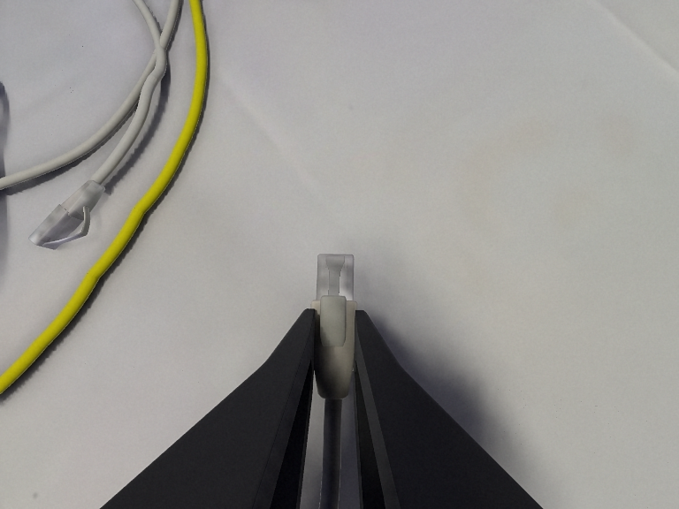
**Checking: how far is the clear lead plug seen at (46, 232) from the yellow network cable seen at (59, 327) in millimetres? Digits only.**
45

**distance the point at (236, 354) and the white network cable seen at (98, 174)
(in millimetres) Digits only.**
113

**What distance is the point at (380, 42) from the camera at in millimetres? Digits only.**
196

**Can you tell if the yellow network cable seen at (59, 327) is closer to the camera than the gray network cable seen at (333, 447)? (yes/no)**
no

